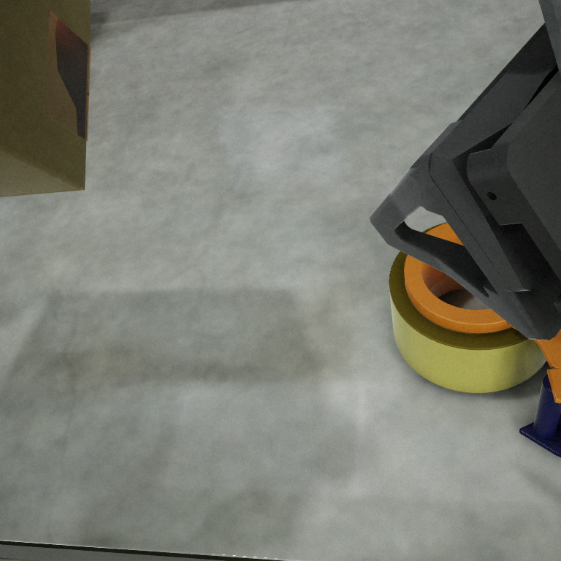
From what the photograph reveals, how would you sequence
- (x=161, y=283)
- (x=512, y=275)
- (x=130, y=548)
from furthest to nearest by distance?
(x=161, y=283), (x=130, y=548), (x=512, y=275)

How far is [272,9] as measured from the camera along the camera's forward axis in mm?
757

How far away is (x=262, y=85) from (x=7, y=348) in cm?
34.8

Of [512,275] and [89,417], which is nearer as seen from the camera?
[512,275]

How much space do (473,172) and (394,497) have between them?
26.3 cm

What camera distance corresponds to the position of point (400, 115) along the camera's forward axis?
59.1 centimetres

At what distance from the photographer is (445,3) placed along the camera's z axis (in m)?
0.697

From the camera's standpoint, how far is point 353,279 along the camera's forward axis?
0.481 metres

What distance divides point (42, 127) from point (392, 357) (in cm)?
25.7

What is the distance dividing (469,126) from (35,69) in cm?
19.3

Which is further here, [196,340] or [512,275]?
[196,340]

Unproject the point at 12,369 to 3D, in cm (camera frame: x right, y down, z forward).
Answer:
(-19.6, 6.5, 48.5)

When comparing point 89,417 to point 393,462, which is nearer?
point 393,462

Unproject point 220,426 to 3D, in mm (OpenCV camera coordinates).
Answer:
(-38, 93, 423)

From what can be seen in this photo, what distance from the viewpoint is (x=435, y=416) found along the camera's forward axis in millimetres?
401

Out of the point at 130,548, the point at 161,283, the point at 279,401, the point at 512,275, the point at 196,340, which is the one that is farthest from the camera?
the point at 161,283

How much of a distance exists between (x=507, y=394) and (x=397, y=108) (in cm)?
30.0

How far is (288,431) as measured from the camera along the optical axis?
41.2cm

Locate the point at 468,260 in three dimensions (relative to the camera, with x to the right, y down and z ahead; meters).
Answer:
(0.062, -0.007, 0.218)

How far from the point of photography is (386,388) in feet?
1.373

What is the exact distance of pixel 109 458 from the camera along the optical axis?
42.3cm

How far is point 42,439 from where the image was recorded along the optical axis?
44.2cm

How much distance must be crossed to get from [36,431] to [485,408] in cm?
29.2
